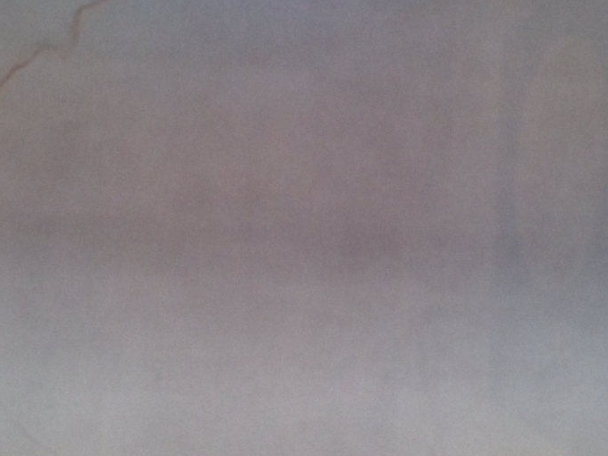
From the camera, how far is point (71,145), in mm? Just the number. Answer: 259
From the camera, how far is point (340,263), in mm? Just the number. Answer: 266
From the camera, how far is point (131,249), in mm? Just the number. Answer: 261
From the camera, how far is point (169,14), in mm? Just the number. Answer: 262
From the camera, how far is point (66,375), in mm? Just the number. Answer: 258
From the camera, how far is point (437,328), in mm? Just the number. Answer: 269
